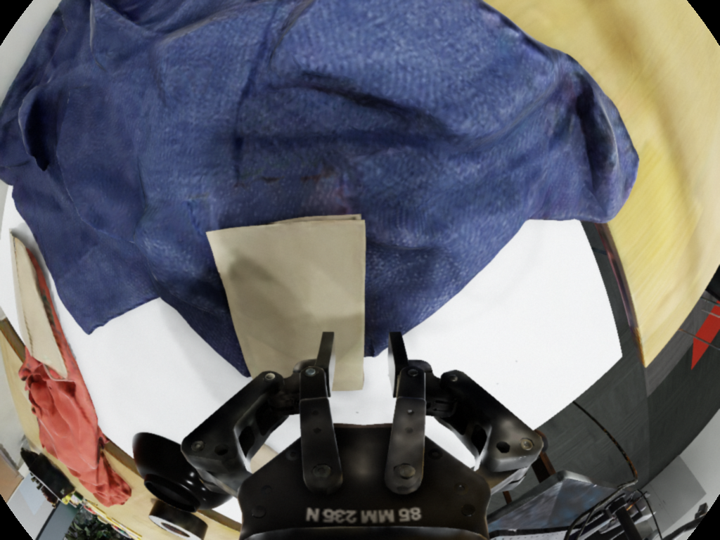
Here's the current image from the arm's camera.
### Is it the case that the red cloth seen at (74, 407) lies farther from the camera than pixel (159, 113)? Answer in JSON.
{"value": true}

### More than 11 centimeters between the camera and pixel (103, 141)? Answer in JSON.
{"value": true}

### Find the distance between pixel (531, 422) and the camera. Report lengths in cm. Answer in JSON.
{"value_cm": 29.7}

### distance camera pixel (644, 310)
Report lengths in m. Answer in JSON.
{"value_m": 0.239}

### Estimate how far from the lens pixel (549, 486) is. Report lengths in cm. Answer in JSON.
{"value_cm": 24.0}

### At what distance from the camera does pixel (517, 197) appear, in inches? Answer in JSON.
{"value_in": 7.4}

